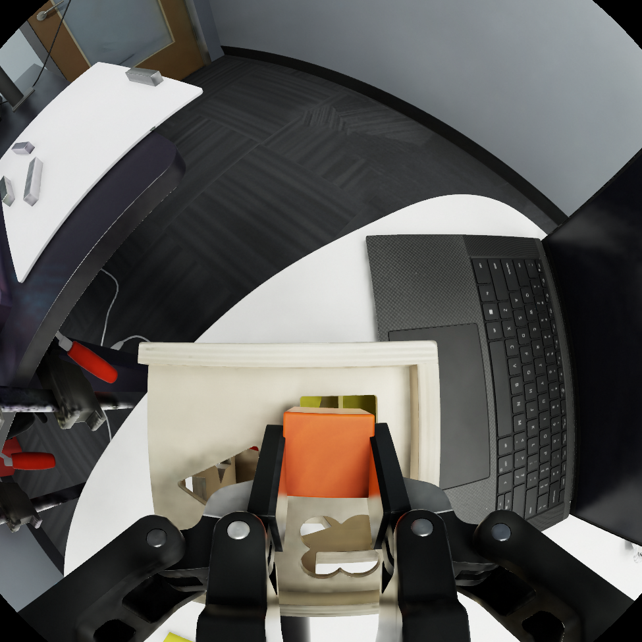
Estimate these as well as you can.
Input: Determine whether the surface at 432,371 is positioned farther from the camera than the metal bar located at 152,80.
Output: no
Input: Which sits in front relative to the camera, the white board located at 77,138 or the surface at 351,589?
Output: surface at 351,589
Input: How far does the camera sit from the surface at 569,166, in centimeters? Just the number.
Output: 78.9
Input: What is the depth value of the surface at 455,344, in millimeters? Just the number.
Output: 247
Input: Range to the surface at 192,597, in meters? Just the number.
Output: 0.046
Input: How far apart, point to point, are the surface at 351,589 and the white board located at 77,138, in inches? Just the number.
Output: 14.8
